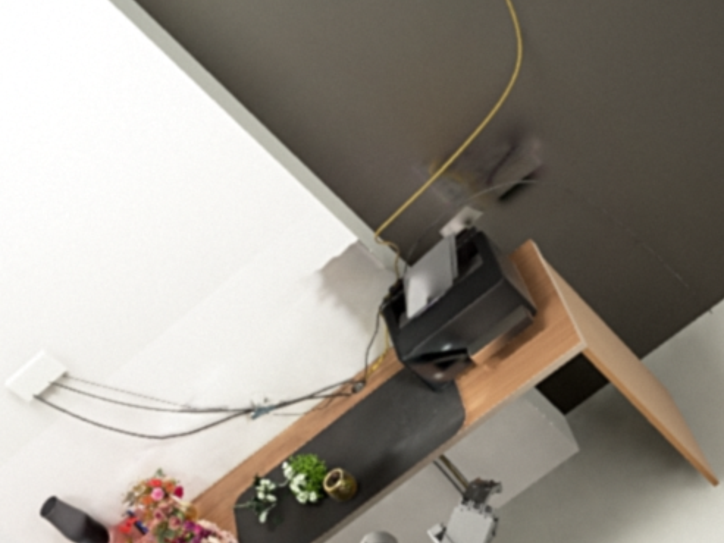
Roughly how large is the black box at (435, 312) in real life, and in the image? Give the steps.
Real size ~ 38.5 cm
Edges: (393, 344), (509, 258)
Size in the image = sqrt((509 - 393)**2 + (344 - 258)**2) = 144 px
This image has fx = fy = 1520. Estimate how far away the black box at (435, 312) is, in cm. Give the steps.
Distance from the camera = focal length * real size / size in the image = 1520 * 38.5 / 144 = 406.4 cm
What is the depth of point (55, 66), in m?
3.638
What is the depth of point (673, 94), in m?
4.163
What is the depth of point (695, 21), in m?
4.036
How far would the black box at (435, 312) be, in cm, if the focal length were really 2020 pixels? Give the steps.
Distance from the camera = focal length * real size / size in the image = 2020 * 38.5 / 144 = 540.1 cm
